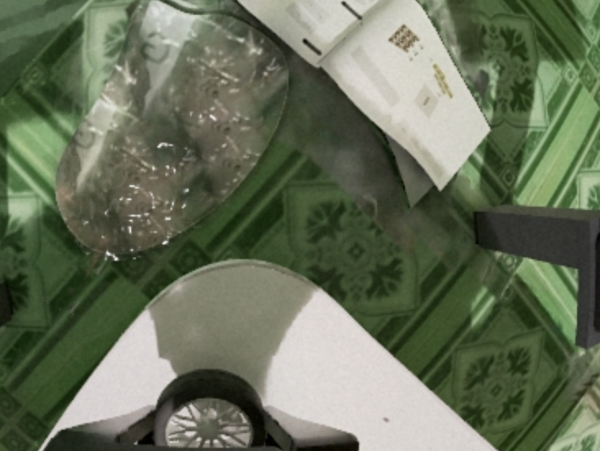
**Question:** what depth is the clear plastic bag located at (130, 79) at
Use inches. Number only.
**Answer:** 15.7

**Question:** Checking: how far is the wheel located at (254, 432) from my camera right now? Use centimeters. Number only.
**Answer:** 17.2

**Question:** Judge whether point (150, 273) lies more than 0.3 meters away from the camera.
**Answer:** yes

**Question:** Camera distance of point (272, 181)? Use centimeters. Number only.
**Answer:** 46.8

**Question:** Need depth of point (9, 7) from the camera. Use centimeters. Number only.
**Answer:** 29.7

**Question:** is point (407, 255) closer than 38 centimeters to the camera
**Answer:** no

